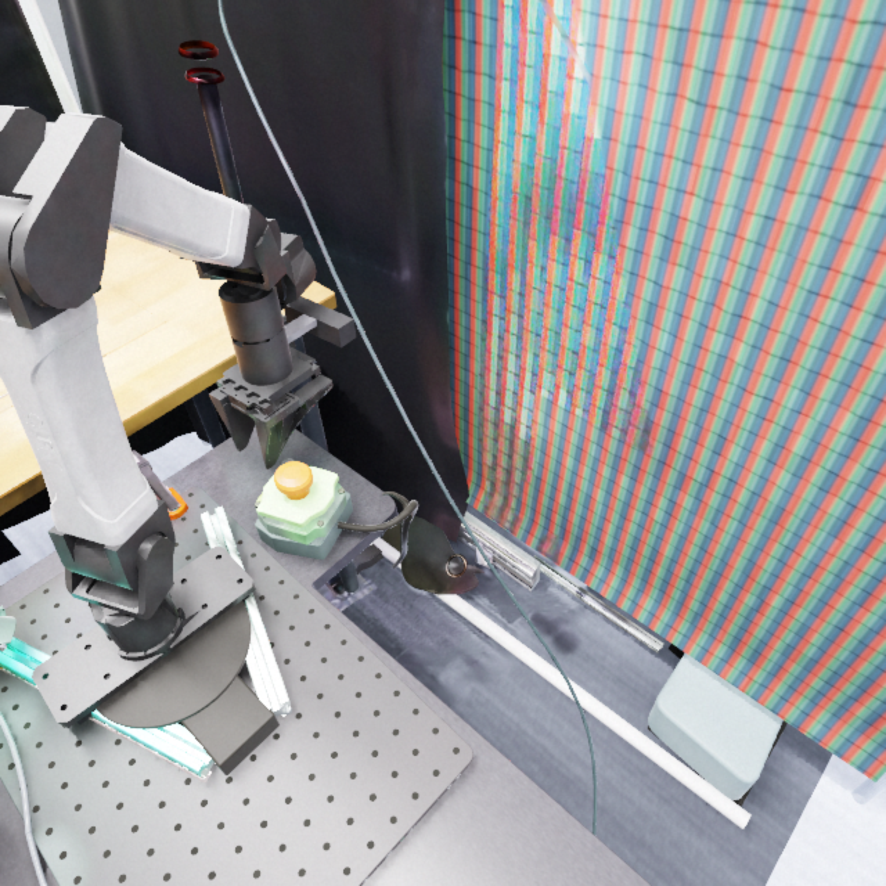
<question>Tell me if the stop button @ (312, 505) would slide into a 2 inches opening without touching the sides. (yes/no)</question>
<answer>no</answer>
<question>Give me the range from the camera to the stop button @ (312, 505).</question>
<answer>29.3 inches</answer>
